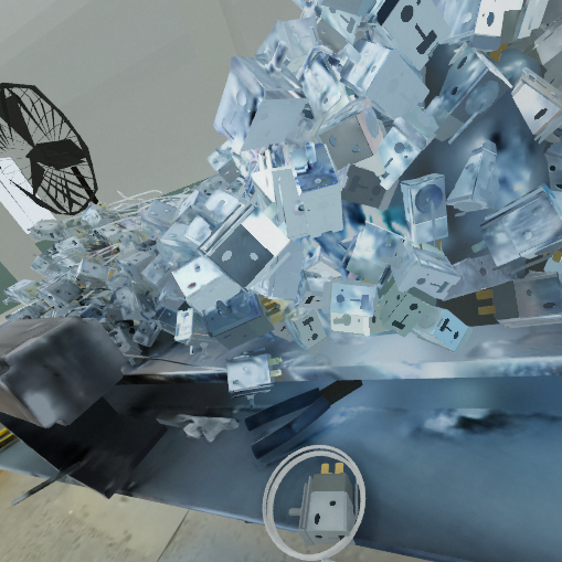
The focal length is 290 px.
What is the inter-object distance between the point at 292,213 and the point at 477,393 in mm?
252

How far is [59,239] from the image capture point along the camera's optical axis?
0.607 m

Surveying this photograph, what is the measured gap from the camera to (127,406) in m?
0.468

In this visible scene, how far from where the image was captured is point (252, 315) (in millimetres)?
213

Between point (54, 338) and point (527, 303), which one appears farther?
point (54, 338)

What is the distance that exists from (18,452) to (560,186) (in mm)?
740

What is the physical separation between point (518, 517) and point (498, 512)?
1.1cm

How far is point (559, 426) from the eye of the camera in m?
0.207

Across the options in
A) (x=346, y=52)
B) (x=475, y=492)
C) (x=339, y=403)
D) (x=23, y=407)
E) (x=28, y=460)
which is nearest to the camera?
(x=346, y=52)

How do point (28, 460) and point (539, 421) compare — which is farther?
point (28, 460)

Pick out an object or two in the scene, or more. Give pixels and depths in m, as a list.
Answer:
- dark grey machine [65,369]: 0.269 m

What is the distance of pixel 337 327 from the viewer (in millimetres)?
237

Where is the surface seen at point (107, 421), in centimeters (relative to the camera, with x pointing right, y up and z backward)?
(-25.1, -20.8, -43.4)

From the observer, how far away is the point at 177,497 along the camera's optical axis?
0.286 meters

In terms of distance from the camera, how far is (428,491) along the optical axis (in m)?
0.203

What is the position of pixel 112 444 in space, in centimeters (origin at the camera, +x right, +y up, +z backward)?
(-21.9, -21.7, -38.5)

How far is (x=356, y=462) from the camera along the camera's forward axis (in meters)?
0.247

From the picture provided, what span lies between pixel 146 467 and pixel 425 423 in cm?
31.8
